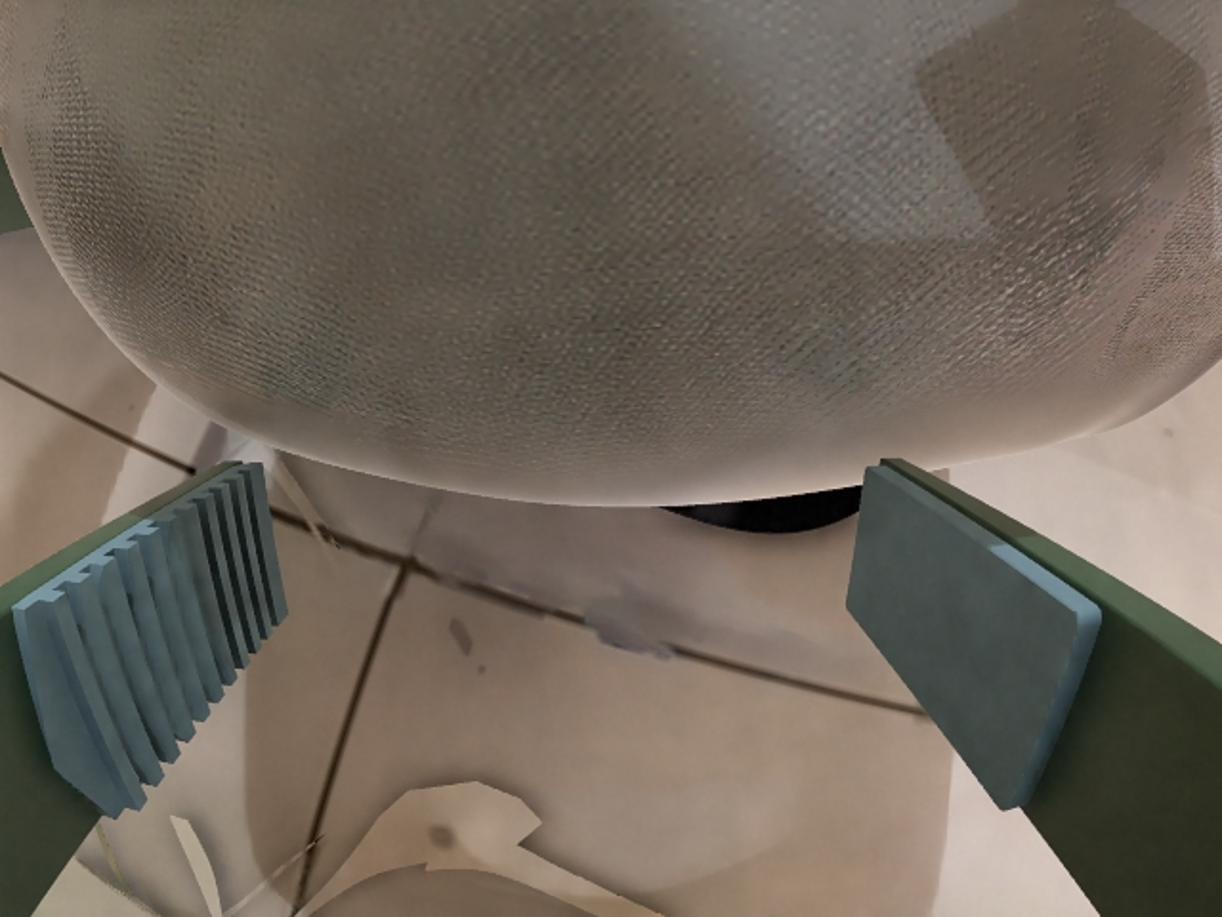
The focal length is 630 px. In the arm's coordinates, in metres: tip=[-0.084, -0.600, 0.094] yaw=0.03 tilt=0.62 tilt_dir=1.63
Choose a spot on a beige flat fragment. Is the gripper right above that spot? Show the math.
Beige flat fragment: pixel (405, 839)
Where the gripper would land: (578, 622)
Offset right in the image ≈ -0.053 m
Offset up in the image ≈ -0.068 m
Image right, in the arm's axes = (cos(yaw), sin(yaw)) = (cos(0.03), sin(0.03)) = (1.000, 0.030)
Image up, in the arm's axes = (-sin(yaw), cos(yaw)) = (-0.030, 1.000)
Move = offset right * image right + offset up * image up = -0.053 * (1.000, 0.030) + (-0.068) * (-0.030, 1.000) = (-0.051, -0.070) m
Goal = tip + move = (-0.084, -0.600) + (-0.051, -0.070) = (-0.135, -0.670) m
Length of the move = sqrt((-0.051)^2 + (-0.070)^2) = 0.087 m
Lined up (within 0.02 m)? 0.087 >= 0.02, so no
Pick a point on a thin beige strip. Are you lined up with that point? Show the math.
Thin beige strip: pixel (199, 872)
Where the gripper would land: (578, 622)
Offset right in the image ≈ -0.128 m
Offset up in the image ≈ -0.092 m
Image right, in the arm's axes = (cos(yaw), sin(yaw)) = (cos(0.03), sin(0.03)) = (1.000, 0.030)
Image up, in the arm's axes = (-sin(yaw), cos(yaw)) = (-0.030, 1.000)
Move = offset right * image right + offset up * image up = -0.128 * (1.000, 0.030) + (-0.092) * (-0.030, 1.000) = (-0.125, -0.096) m
Goal = tip + move = (-0.084, -0.600) + (-0.125, -0.096) = (-0.209, -0.696) m
Length of the move = sqrt((-0.125)^2 + (-0.096)^2) = 0.158 m
Lined up (within 0.02 m)? 0.158 >= 0.02, so no
